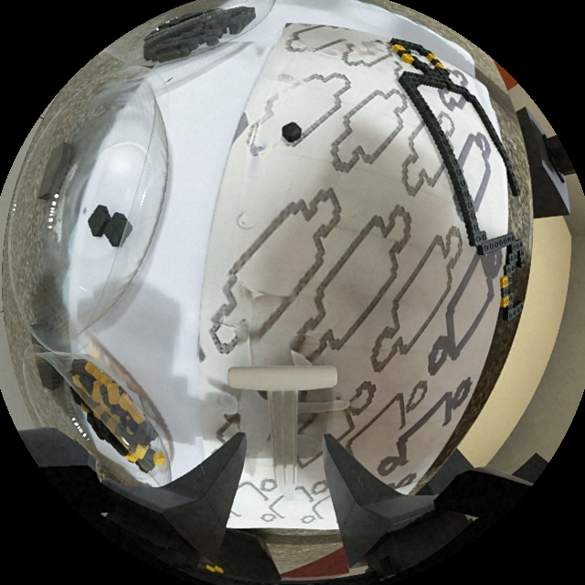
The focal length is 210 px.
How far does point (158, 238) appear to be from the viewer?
9.9cm

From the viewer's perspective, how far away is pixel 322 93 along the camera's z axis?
0.088 meters

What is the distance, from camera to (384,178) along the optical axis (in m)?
0.096

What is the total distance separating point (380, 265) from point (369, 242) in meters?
0.013

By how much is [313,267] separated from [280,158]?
2.33 inches

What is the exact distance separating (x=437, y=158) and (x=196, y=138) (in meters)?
0.149

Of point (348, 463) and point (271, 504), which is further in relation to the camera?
point (271, 504)

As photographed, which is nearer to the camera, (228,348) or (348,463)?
(348,463)

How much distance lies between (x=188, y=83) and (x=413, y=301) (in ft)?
0.686

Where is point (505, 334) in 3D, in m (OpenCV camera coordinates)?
(0.187, 0.036, 0.116)

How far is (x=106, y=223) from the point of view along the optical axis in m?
0.089

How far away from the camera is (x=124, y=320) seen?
0.104 m

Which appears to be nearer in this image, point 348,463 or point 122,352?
point 348,463

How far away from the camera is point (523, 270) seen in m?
0.110

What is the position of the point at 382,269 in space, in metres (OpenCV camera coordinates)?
(0.046, -0.012, 0.102)

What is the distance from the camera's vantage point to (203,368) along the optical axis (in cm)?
10.6

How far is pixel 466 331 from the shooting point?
10.7cm
